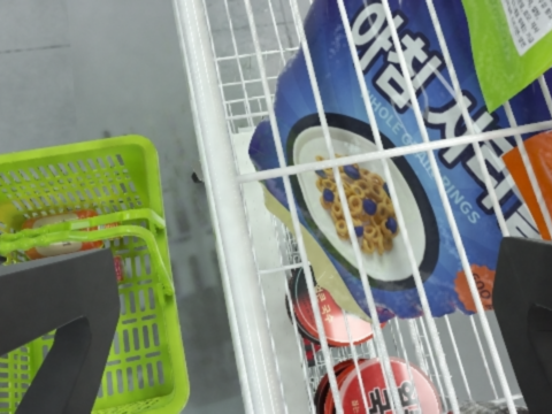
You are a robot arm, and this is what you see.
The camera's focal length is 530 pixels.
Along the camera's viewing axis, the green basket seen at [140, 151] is 68.7 cm out.
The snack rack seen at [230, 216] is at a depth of 22.9 cm.
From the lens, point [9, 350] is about 6.6 cm away.
